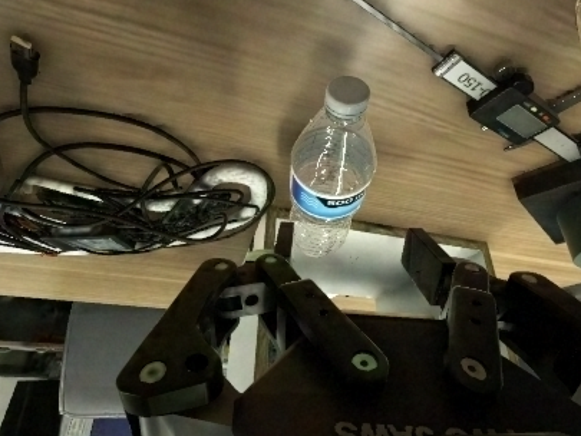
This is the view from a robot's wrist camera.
Q1. I need to know: is the water bottle near (x=317, y=188) over 30 centimetres from the camera? True or false?
A1. False.

Q2. I need to know: is the digital caliper near (x=531, y=119) over 11 centimetres from the camera? True or false?
A2. True.

Q3. I need to know: is the black square block near (x=537, y=200) over 20 centimetres from the camera? True or false?
A3. True.

Q4. I need to know: is the surface at (x=428, y=412) over 4 centimetres from the camera? True or false?
A4. True.

Q5. I need to know: is the surface at (x=81, y=69) over 9.1 centimetres from the camera? True or false?
A5. True.

Q6. I need to know: is the surface at (x=443, y=220) over 70 centimetres from the camera? True or false?
A6. False.

Q7. Find the depth of the surface at (x=227, y=244). Report lengths in cm. Roughly is fine. Say it as you would aloud.
A7. Forty-eight centimetres.

